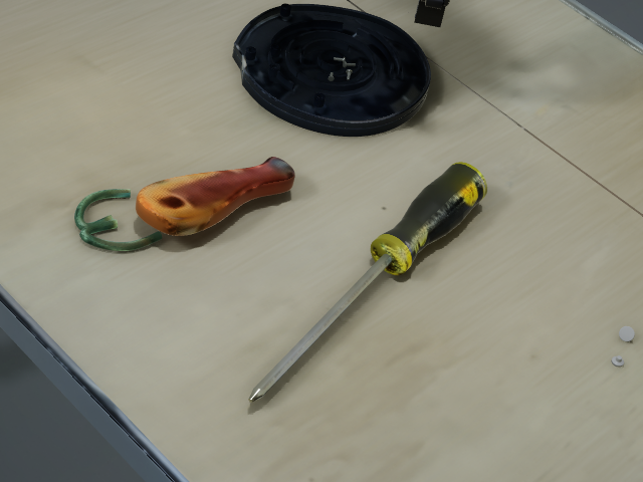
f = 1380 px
Q1. Tell me the distance from the camera to the spot at column 307, row 44.
A: 1.820 m
B: 1.033 m
A1. B

Q2. Is the black ribbed round cap near column 296, row 75 nearer the camera than the spot at column 391, row 251 is?
A: Yes
B: No
A2. B

Q3. Estimate how far from the lens the spot at column 380, row 18 is.
A: 1.072 m
B: 0.514 m
A3. A

Q4. How far is the spot at column 407, row 234 located from the black ribbed round cap near column 296, row 75?
A: 0.187 m
B: 0.387 m
C: 0.269 m
D: 0.130 m
A4. A

